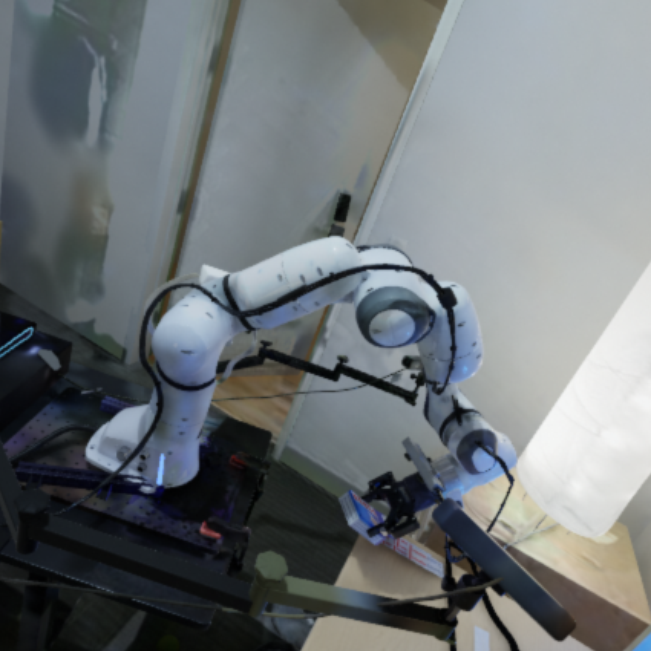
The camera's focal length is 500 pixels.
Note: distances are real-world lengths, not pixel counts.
* **est. distance point (x=20, y=443) to point (x=576, y=484):** 4.2 ft
* **depth at point (x=423, y=265):** 6.2 ft
* **point (x=576, y=484) camera distance:** 4.2 ft
* **point (x=201, y=187) vs point (x=43, y=556) nearer:** point (x=43, y=556)
